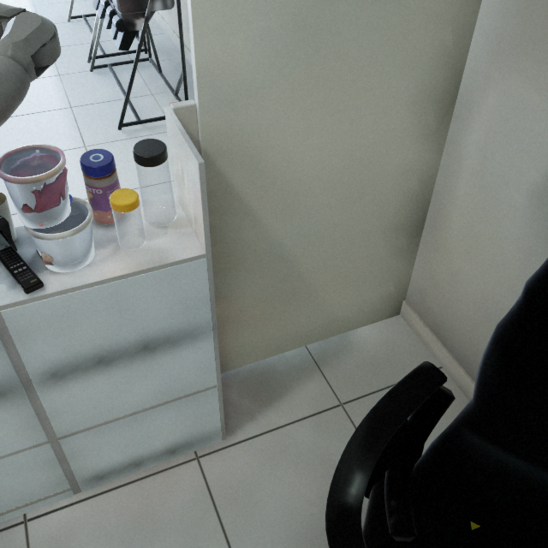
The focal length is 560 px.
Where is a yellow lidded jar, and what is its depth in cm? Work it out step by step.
Pixel: (123, 223)
Opposite edges: (116, 230), (143, 225)
Span in pixels = √((143 − 116)² + (230 − 225)²) = 27 px
Physical span ≈ 6.7 cm
Distance = focal length × physical span ÷ span in pixels = 560 × 6.7 ÷ 27 = 139.0 cm
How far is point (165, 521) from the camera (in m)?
1.79
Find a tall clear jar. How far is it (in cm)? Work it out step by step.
Pixel: (151, 189)
Opposite edges: (140, 194), (172, 189)
Span in pixels = √((172 − 140)² + (194 − 189)²) = 32 px
Physical span ≈ 8.2 cm
Distance = focal length × physical span ÷ span in pixels = 560 × 8.2 ÷ 32 = 143.5 cm
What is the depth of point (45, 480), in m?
1.73
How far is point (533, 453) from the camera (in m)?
1.12
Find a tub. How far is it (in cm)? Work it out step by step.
Pixel: (56, 247)
Opposite edges: (38, 255), (91, 223)
Span in pixels = √((91 − 38)² + (255 − 223)²) = 62 px
Physical span ≈ 15.5 cm
Distance = focal length × physical span ÷ span in pixels = 560 × 15.5 ÷ 62 = 140.0 cm
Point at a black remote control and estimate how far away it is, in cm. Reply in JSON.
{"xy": [32, 279], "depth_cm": 130.2}
